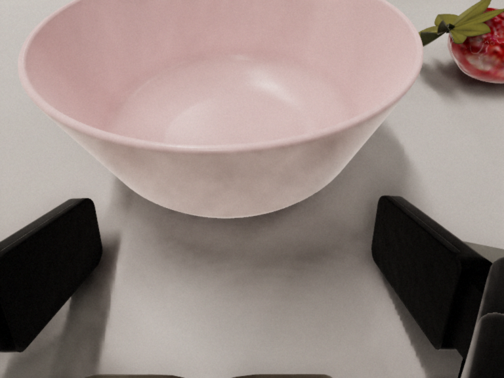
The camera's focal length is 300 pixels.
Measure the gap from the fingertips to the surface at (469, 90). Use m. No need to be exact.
About 0.14 m.
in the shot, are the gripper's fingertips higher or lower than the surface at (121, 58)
Lower.
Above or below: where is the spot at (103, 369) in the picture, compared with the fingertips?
Below.
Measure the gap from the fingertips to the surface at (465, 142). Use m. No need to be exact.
About 0.10 m.
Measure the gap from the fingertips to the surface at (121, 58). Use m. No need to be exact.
About 0.08 m.
